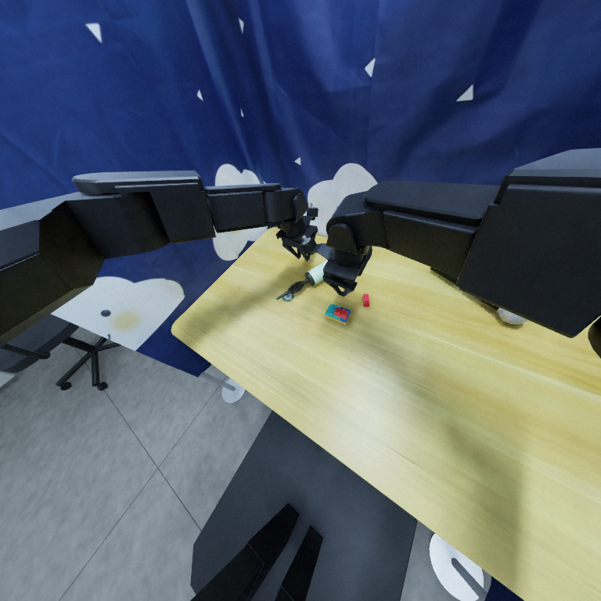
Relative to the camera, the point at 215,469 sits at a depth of 1011 millimetres.
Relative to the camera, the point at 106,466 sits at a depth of 1127 millimetres.
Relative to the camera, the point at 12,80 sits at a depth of 306 millimetres.
